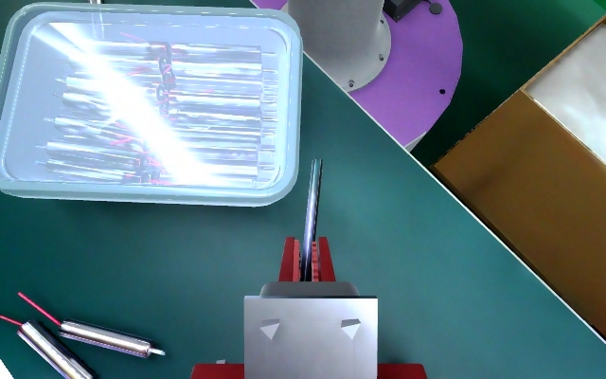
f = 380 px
Is the translucent lid near 117,65 at a distance of less than 7 centimetres from the tips of the gripper fingers? (Y/N)
N
Looking down the gripper's axis, how far ahead of the tips is the silver cylinder near 65,366, in cm? Just the number.
1.8
lateral/vertical alignment correction for the silver cylinder near 65,366
Report lengths in cm.
15.2 left / 9.8 down
